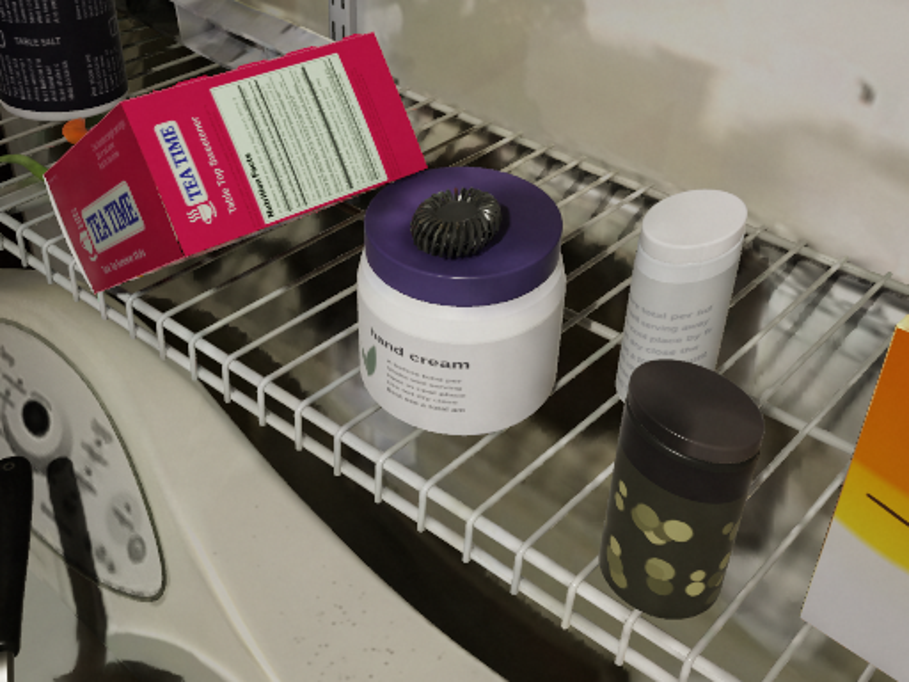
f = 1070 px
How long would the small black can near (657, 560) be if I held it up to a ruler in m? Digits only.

0.093

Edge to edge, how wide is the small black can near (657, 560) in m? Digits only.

0.046

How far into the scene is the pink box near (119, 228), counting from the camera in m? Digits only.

0.471

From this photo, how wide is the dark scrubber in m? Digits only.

0.037

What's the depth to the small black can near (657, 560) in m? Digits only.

0.374

